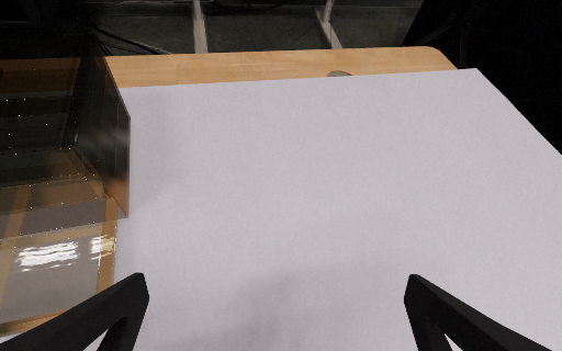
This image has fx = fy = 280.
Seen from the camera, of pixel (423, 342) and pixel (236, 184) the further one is pixel (236, 184).
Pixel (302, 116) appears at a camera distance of 36.5 cm.
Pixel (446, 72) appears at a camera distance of 47.3 cm.
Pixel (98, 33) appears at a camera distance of 137.1 cm.
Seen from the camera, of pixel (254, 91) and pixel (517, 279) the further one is pixel (254, 91).
